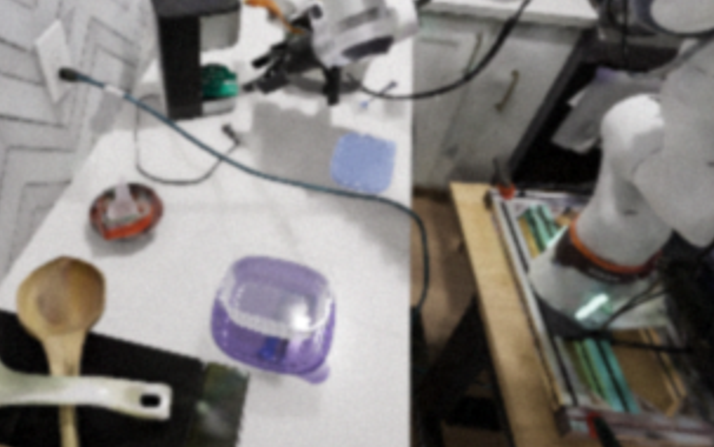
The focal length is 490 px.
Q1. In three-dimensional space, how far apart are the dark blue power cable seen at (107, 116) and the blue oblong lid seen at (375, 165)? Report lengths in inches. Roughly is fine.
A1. 21

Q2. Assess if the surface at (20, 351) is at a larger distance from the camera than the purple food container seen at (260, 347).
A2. no

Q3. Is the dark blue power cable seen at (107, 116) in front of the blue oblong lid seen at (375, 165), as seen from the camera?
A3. yes

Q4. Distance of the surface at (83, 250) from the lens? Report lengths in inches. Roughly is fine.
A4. 29

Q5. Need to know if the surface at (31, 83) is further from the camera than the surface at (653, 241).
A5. no

